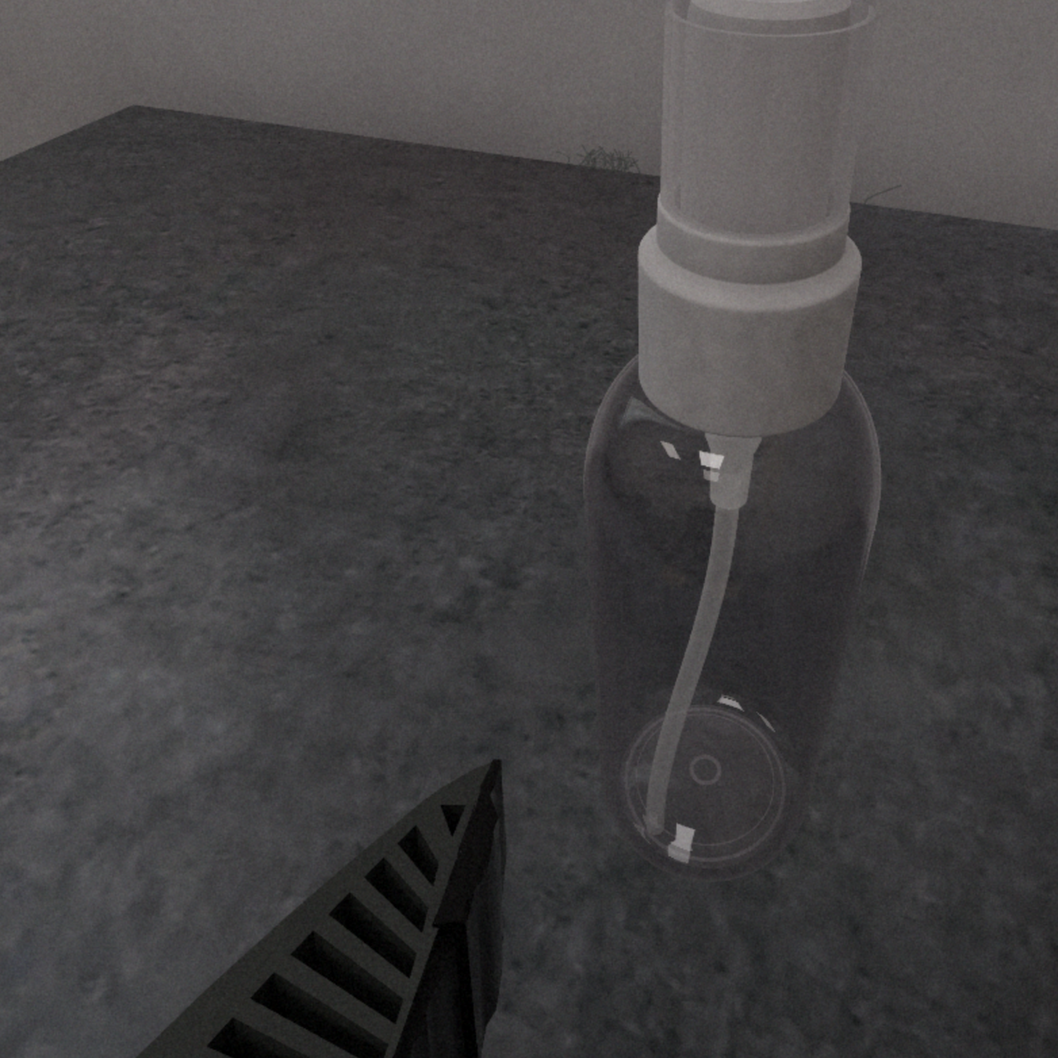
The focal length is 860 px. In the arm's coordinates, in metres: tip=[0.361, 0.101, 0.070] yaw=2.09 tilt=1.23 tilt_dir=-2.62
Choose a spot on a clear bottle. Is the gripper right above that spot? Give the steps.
Clear bottle: at (700, 738)
Spot straight below the gripper: (652, 1013)
Offset right in the picture ≈ 0.006 m
Offset up in the picture ≈ 0.017 m
Picture right, in the arm's axes = (cos(yaw), sin(yaw)) = (cos(2.09), sin(2.09)) = (-0.496, 0.868)
Picture up, in the arm's axes = (-sin(yaw), cos(yaw)) = (-0.868, -0.496)
Move = offset right × picture right + offset up × picture up = 0.006 × (-0.496, 0.868) + 0.017 × (-0.868, -0.496) = (-0.018, -0.003) m
New position = tip + move = (0.361, 0.101) + (-0.018, -0.003) = (0.343, 0.098) m
Length of the move = √((-0.018)² + (-0.003)²) = 0.018 m
Lined up (within 0.02 m)? 0.018 < 0.02, so yes
